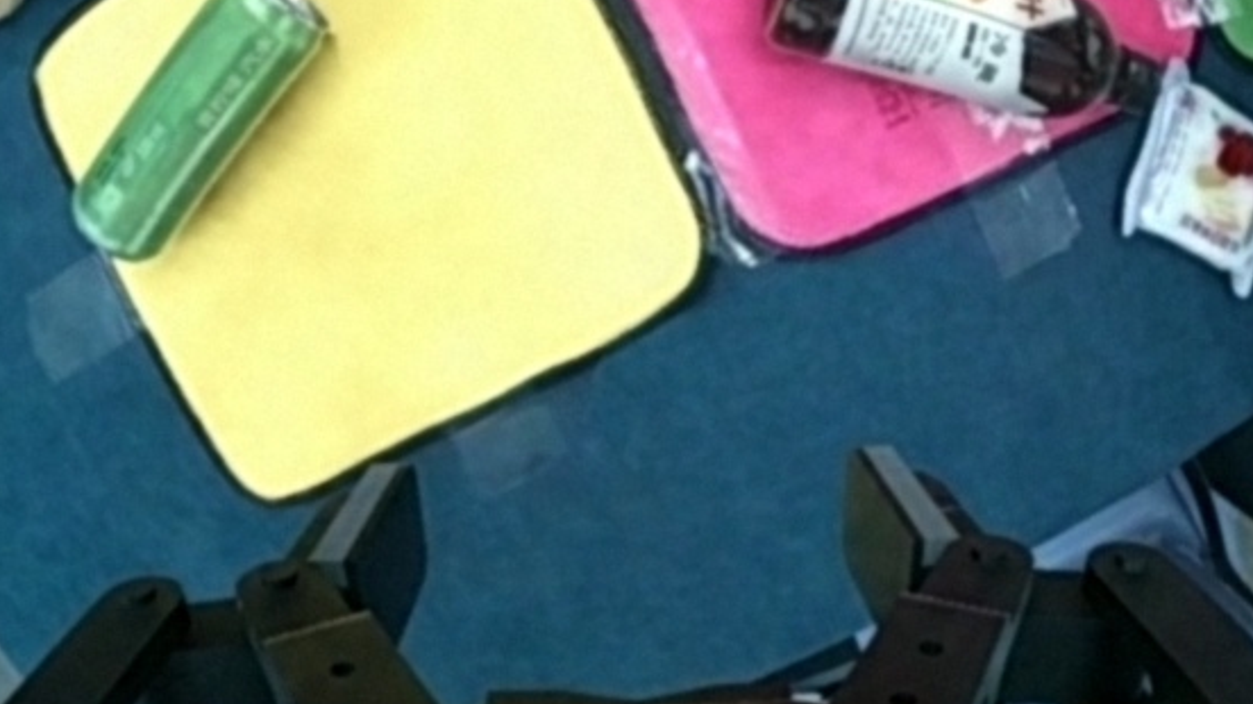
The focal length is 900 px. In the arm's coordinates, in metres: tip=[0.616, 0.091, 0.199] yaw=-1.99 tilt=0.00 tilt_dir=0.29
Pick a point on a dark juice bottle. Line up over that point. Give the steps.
Dark juice bottle: pixel (1015, 10)
Spot straight below the gripper: (626, 246)
Gap right in the picture ≈ 0.167 m
Gap up in the picture ≈ 0.107 m
Picture right, in the arm's axes = (cos(yaw), sin(yaw)) = (cos(-1.99), sin(-1.99)) = (-0.407, -0.913)
Picture up, in the arm's axes = (-sin(yaw), cos(yaw)) = (0.913, -0.407)
Move = gap right × picture right + gap up × picture up = 0.167 × (-0.407, -0.913) + 0.107 × (0.913, -0.407) = (0.030, -0.196) m
Goal = tip + move = (0.616, 0.091) + (0.030, -0.196) = (0.646, -0.105) m
Distance to move = √(0.030² + (-0.196)²) = 0.198 m
Lined up already (within 0.02 m)? 0.198 ≥ 0.02, so no
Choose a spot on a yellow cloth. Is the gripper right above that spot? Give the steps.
Yellow cloth: pixel (461, 275)
Spot straight below the gripper: (626, 246)
Gap right in the picture ≈ -0.081 m
Gap up in the picture ≈ -0.011 m
Picture right, in the arm's axes = (cos(yaw), sin(yaw)) = (cos(-1.99), sin(-1.99)) = (-0.407, -0.913)
Picture up, in the arm's axes = (-sin(yaw), cos(yaw)) = (0.913, -0.407)
Move = gap right × picture right + gap up × picture up = -0.081 × (-0.407, -0.913) + (-0.011) × (0.913, -0.407) = (0.023, 0.078) m
Goal = tip + move = (0.616, 0.091) + (0.023, 0.078) = (0.639, 0.169) m
Distance to move = √(0.023² + 0.078²) = 0.081 m
Lined up (within 0.02 m)? 0.081 ≥ 0.02, so no
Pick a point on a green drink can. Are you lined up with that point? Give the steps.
Green drink can: pixel (266, 17)
Spot straight below the gripper: (626, 246)
Gap right in the picture ≈ -0.150 m
Gap up in the picture ≈ 0.116 m
Picture right, in the arm's axes = (cos(yaw), sin(yaw)) = (cos(-1.99), sin(-1.99)) = (-0.407, -0.913)
Picture up, in the arm's axes = (-sin(yaw), cos(yaw)) = (0.913, -0.407)
Move = gap right × picture right + gap up × picture up = -0.150 × (-0.407, -0.913) + 0.116 × (0.913, -0.407) = (0.167, 0.090) m
Goal = tip + move = (0.616, 0.091) + (0.167, 0.090) = (0.783, 0.181) m
Distance to move = √(0.167² + 0.090²) = 0.190 m
Lined up (within 0.02 m)? 0.190 ≥ 0.02, so no
